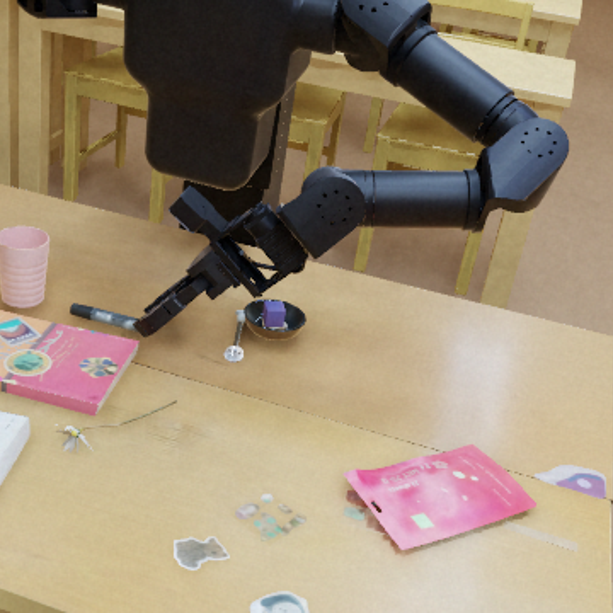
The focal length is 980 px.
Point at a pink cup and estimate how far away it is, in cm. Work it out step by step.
Pixel: (26, 278)
Edges: (22, 226), (22, 308)
Apparent size = 308 - 226 = 82 px
Physical size ≈ 12.3 cm
Distance from the camera = focal length × physical size / apparent size = 980 × 12.3 / 82 = 147.0 cm
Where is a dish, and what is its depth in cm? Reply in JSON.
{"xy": [252, 310], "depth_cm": 148.9}
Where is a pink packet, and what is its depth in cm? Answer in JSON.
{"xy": [470, 486], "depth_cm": 118.7}
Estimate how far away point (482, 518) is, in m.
1.148
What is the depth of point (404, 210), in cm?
123.9
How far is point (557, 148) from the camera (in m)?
1.211
